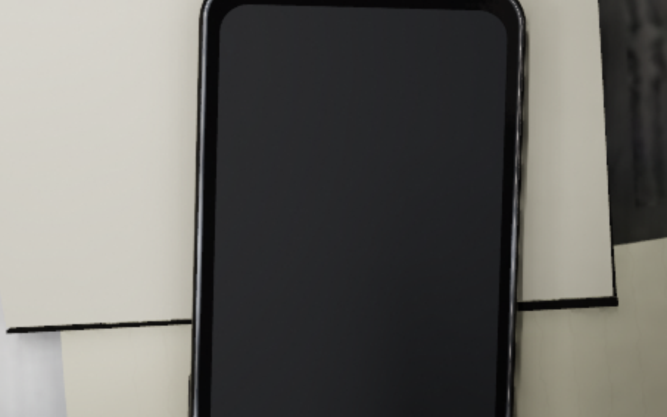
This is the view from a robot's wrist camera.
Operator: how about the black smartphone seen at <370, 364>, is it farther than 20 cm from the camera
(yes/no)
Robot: Yes
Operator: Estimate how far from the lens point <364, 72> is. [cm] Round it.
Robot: 26 cm
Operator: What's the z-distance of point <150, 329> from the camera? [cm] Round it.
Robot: 27 cm
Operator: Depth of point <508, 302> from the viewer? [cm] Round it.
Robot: 26 cm
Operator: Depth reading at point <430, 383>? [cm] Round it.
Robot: 26 cm
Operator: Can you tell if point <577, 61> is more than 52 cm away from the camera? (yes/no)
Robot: No
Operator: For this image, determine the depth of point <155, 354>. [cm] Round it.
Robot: 27 cm
